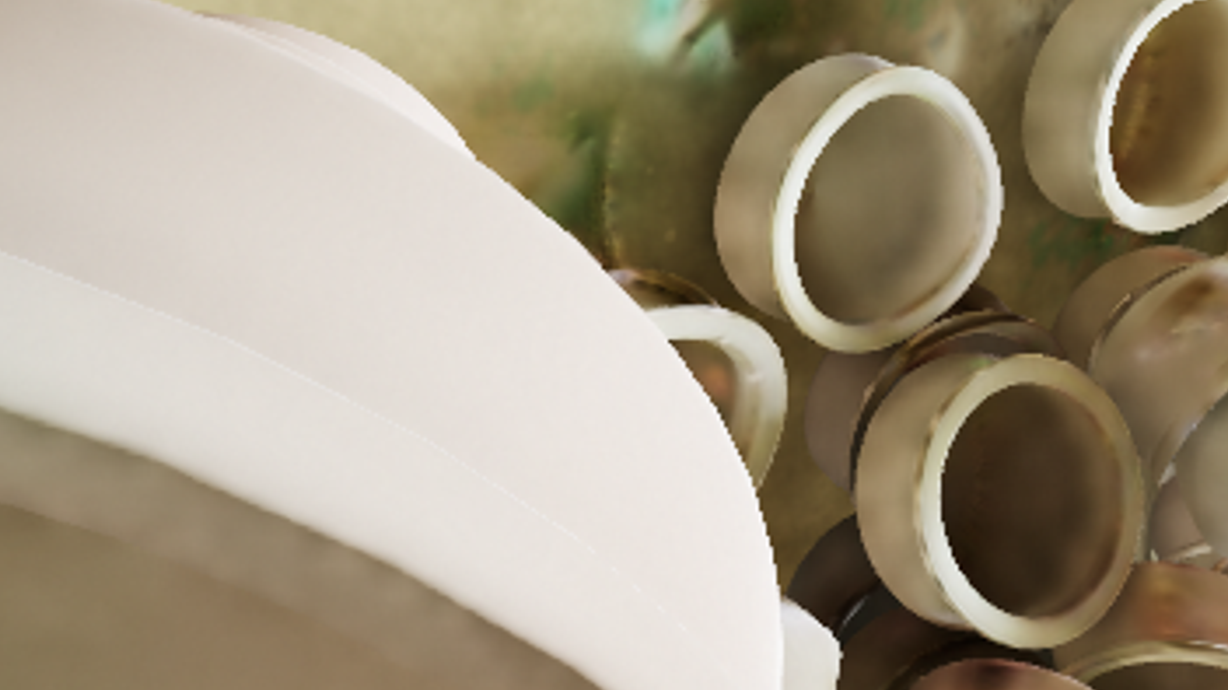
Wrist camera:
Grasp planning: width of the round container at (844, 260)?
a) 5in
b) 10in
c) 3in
a)
